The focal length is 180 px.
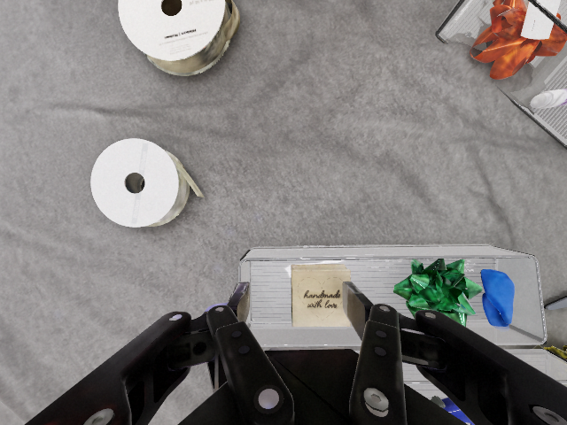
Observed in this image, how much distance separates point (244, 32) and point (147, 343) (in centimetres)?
26.5

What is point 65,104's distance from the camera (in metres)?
0.192

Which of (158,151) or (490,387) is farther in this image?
(158,151)

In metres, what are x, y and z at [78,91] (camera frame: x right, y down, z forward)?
(-0.213, -0.126, 0.192)

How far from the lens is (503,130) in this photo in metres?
0.189

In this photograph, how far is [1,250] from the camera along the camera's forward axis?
19.4 cm

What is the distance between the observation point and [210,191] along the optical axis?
0.628 ft

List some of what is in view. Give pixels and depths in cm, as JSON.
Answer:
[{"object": "white ribbon spool", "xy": [164, 191], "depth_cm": 17.1}]

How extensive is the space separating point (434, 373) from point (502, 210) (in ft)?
0.667

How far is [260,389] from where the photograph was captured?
0.152 ft

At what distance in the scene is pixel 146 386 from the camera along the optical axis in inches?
2.55

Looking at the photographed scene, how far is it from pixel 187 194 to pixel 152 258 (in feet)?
0.252

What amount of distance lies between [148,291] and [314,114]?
0.820ft

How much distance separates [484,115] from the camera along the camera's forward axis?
18.9 cm

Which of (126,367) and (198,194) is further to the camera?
(198,194)

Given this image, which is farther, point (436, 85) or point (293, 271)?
point (436, 85)

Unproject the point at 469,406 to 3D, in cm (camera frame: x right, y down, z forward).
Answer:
(6.7, 7.0, 6.6)

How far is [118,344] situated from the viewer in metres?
0.192
